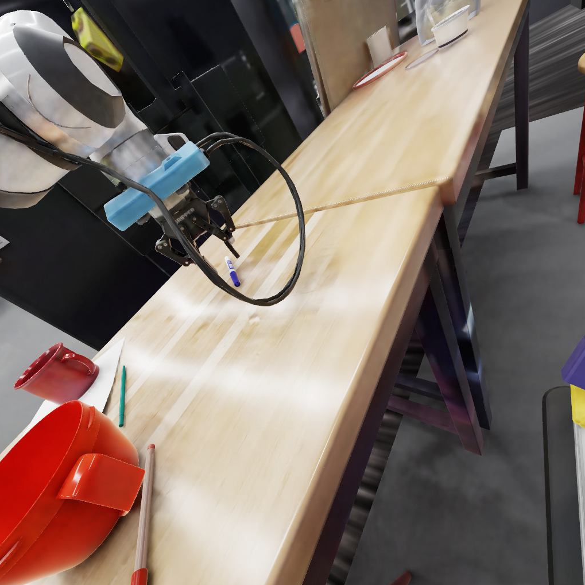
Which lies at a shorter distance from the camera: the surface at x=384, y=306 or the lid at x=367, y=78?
surface at x=384, y=306
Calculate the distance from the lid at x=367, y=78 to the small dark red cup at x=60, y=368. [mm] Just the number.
1487
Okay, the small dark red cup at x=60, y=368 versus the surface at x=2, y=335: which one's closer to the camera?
small dark red cup at x=60, y=368
